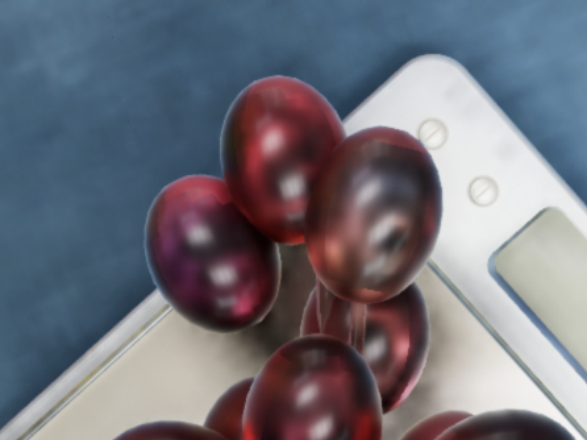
The camera sees the surface at <432, 407> at a depth of 0.189 metres.
The nearer to the camera, of the surface at <242, 95> and the surface at <327, 83>, is the surface at <242, 95>.
As the crow flies, the surface at <432, 407> to the surface at <242, 95> is 0.061 metres.
The direct distance between the surface at <119, 275> and the surface at <216, 378> works out to 0.028 metres.
The actual distance between the surface at <327, 83> and the surface at <540, 402> is close to 0.061 metres.
The range from the camera to the surface at <540, 402> is 0.189 metres.
